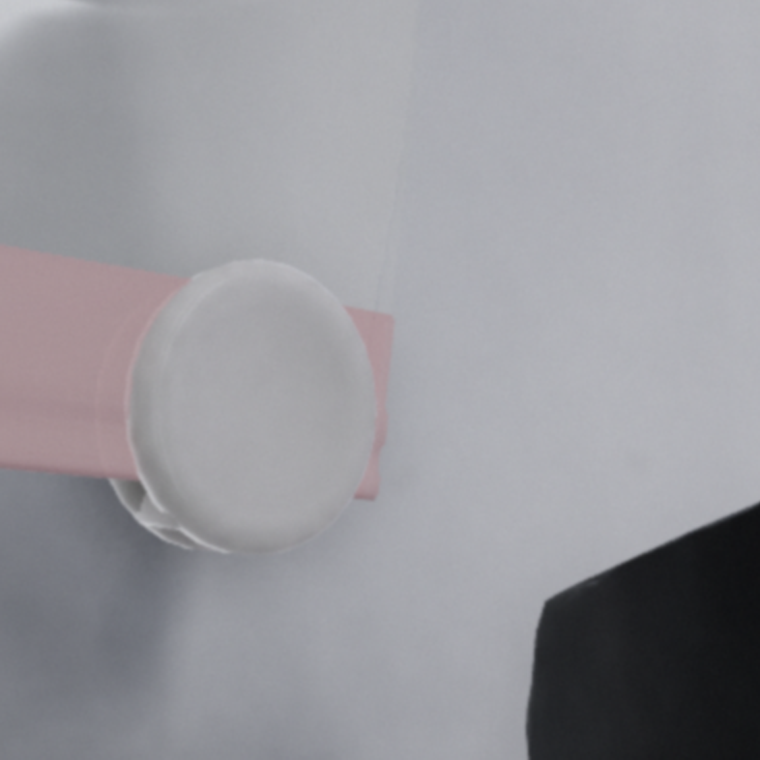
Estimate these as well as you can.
- wrist-cam vertical offset from the gripper axis to pixel column 742, row 125 (cm): up 0.9
- pixel column 402, row 568 L/R of the jaws: right
- lateral correction for pixel column 742, row 125: right
- pixel column 742, row 125 forward distance from tips along the gripper's pointing direction (cm): 8.9
- pixel column 402, row 568 vertical misalignment, end effector frame (cm): down 2.0
